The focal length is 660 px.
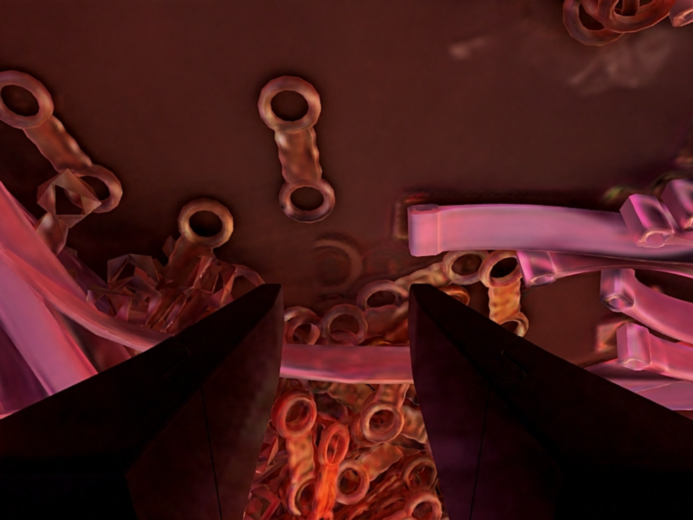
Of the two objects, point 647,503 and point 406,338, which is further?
point 406,338

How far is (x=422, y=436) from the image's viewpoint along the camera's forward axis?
12.40 inches

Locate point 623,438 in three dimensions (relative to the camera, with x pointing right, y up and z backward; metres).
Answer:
(0.028, -0.018, -0.066)

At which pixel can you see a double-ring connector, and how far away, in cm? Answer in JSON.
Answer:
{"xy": [302, 139], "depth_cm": 22.5}

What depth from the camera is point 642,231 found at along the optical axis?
8.85 inches

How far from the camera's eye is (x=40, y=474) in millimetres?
60

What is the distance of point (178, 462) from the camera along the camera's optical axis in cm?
7.4

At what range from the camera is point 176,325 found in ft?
0.865

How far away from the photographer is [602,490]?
0.061 metres

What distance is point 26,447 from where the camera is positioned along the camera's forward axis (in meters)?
0.064

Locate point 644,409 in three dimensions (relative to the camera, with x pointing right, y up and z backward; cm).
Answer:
(3.3, -1.6, -7.2)

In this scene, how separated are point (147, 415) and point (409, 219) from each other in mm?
180

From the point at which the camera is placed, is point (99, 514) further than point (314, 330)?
No

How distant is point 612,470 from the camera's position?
0.060m

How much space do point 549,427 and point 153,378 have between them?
0.047 meters

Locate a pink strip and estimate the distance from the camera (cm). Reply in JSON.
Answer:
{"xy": [595, 231], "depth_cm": 24.5}

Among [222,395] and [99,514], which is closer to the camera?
[99,514]

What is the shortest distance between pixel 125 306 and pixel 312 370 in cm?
7.5
